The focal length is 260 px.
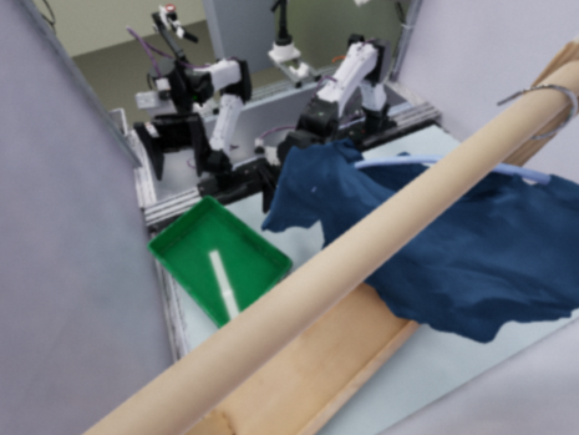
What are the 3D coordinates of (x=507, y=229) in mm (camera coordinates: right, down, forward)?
(243, 14, 319)

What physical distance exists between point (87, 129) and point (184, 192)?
340mm

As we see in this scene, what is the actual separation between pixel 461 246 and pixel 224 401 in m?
0.57

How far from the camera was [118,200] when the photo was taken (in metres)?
0.71

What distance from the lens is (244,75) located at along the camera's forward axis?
783mm

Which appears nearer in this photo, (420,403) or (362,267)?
(362,267)

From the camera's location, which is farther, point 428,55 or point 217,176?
point 428,55

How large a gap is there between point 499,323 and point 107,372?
0.68 metres

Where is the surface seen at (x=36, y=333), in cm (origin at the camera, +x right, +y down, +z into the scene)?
(-32.0, 14.5, 28.9)

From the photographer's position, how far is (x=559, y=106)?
8.68 inches

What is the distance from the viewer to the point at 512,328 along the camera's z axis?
0.67 metres

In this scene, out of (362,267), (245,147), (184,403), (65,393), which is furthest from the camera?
(245,147)

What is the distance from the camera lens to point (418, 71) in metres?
1.15

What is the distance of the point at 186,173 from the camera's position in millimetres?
959

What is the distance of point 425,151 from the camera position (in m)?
1.00

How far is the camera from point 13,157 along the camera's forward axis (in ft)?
1.18

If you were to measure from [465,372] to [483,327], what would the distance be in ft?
0.66
